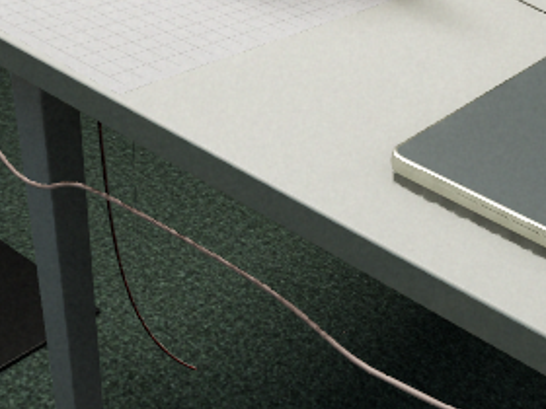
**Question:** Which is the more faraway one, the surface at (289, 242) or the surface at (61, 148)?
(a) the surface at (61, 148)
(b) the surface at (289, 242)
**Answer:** (b) the surface at (289, 242)

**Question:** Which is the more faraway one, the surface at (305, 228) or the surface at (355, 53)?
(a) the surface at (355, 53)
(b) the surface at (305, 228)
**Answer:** (a) the surface at (355, 53)

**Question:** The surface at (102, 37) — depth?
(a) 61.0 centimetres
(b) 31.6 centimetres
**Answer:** (a) 61.0 centimetres

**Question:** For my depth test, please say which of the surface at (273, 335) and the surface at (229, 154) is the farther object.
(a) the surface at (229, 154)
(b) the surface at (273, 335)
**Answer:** (b) the surface at (273, 335)

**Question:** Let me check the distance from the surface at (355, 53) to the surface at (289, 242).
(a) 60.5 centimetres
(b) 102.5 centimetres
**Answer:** (b) 102.5 centimetres

